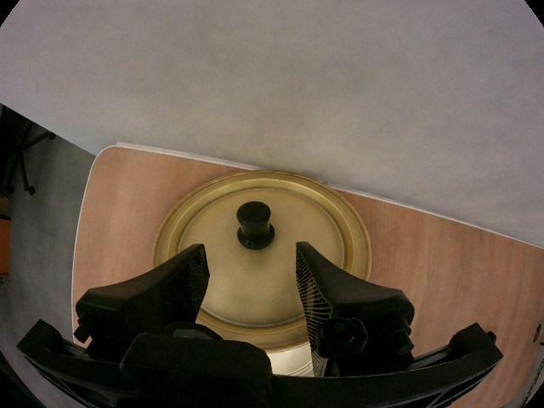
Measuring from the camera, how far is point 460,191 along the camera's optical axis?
15.0cm

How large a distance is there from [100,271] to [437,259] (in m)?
0.412

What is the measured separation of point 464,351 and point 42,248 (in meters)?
1.760

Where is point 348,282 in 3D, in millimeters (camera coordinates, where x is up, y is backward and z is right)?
(-25, -66, 25)

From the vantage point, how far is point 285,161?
0.198m

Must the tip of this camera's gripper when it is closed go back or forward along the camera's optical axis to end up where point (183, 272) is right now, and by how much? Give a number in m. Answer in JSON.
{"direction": "back", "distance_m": 0.032}

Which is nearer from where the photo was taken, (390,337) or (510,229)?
(390,337)

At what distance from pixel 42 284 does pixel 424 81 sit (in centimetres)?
183.3

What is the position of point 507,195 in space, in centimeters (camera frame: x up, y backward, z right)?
(0.8, -11.7, 20.6)

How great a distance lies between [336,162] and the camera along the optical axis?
172 millimetres

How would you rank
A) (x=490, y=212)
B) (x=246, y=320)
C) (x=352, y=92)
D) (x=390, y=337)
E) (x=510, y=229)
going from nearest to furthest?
1. (x=390, y=337)
2. (x=352, y=92)
3. (x=246, y=320)
4. (x=490, y=212)
5. (x=510, y=229)

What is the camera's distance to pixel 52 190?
92.4 cm

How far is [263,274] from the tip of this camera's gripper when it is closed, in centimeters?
2.9

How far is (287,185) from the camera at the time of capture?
0.215m

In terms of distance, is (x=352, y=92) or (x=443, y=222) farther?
(x=443, y=222)

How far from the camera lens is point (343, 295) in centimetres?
5.4

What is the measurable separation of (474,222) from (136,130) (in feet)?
1.415

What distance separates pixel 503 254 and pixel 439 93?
0.388m

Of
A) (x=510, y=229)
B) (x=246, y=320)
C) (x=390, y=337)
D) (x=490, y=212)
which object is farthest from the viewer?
(x=510, y=229)

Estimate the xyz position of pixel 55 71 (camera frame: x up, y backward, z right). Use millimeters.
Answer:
(91, -82, -149)

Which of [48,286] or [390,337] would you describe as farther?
[48,286]

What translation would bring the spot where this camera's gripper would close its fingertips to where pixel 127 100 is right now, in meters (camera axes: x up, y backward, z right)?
(0.104, -0.008, -0.093)

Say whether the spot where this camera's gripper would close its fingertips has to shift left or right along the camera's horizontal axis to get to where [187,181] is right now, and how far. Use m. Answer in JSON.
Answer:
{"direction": "left", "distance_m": 0.078}

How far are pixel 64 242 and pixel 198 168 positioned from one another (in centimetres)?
133.7

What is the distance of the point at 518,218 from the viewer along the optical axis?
6.03 inches

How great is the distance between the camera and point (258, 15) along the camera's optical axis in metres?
0.056

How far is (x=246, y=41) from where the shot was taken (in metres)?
0.070
